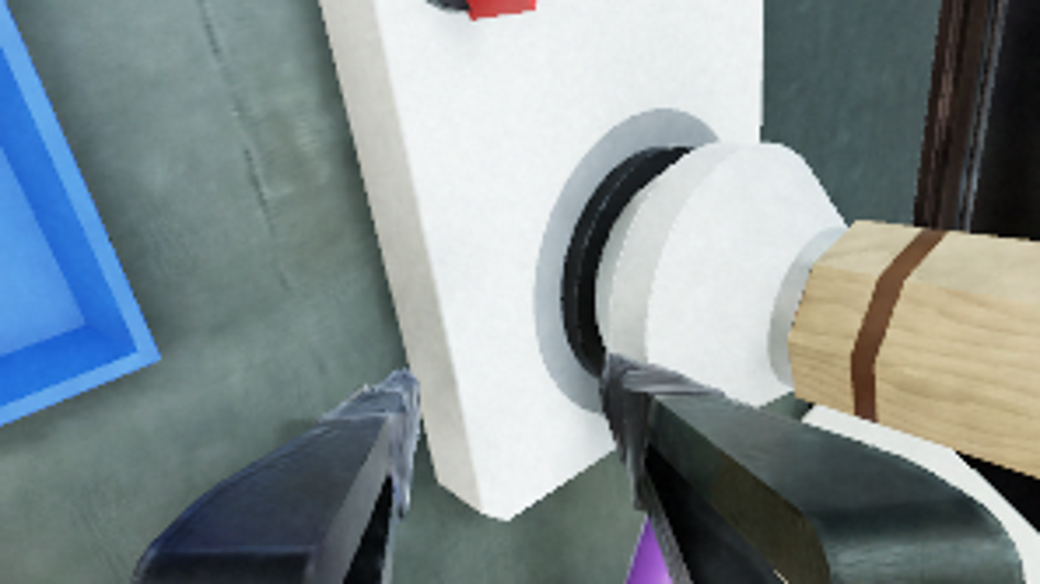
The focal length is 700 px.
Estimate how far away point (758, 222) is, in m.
0.162
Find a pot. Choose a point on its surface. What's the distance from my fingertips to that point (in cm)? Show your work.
Where the fingertips would meet: pixel (505, 373), depth: about 14.7 cm
Pot: pixel (702, 295), depth: about 16.3 cm
Forward = object depth - fingertip depth = 16.3 - 14.7 = 1.6 cm
Right of the fingertips: about 4.7 cm
Down from the fingertips: about -1.8 cm
Total distance = sqrt(forward^2 + right^2 + down^2) = sqrt(1.6^2 + 4.7^2 + (-1.8)^2) = 5.3 cm
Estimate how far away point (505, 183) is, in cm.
17.1
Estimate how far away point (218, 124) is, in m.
0.152
